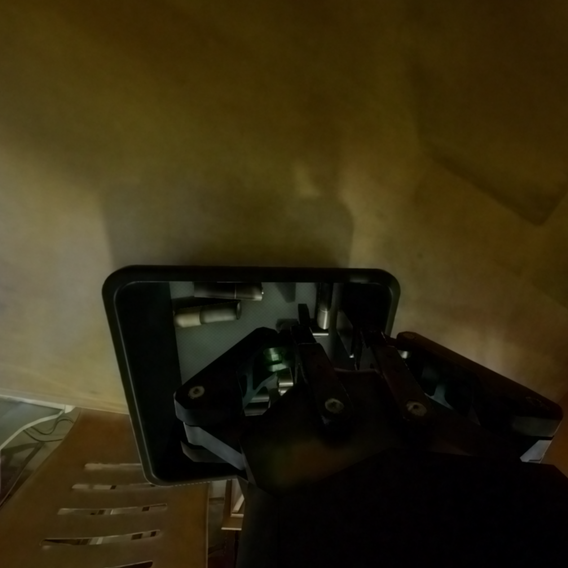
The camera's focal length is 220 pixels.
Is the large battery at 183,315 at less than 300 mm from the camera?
yes
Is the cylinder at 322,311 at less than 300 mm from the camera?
yes
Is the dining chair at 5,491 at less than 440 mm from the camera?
no
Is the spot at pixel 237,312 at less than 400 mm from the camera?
yes
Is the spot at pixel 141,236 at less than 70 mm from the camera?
no
